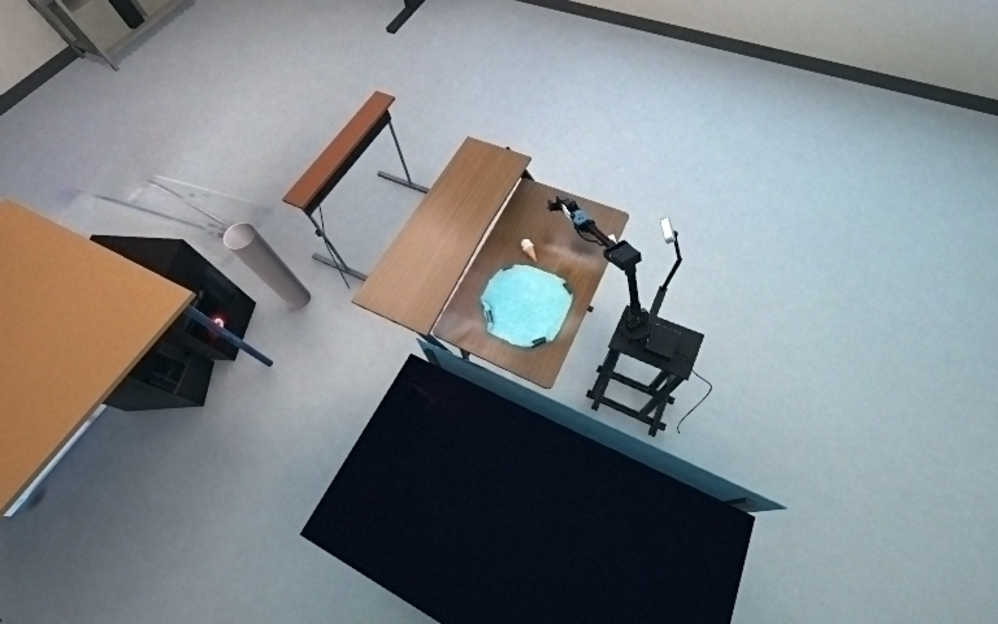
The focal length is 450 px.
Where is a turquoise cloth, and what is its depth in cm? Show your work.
Position in the image: (517, 319)
Edges: (486, 288), (562, 322)
Size in pixels = √((562 - 486)² + (322 - 288)²) = 83 px
Physical size ≈ 30.9 cm
Depth = focal length × physical size / size in pixels = 450 × 30.9 / 83 = 167.5 cm
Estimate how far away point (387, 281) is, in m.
1.561
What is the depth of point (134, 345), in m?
1.662
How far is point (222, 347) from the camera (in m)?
2.304
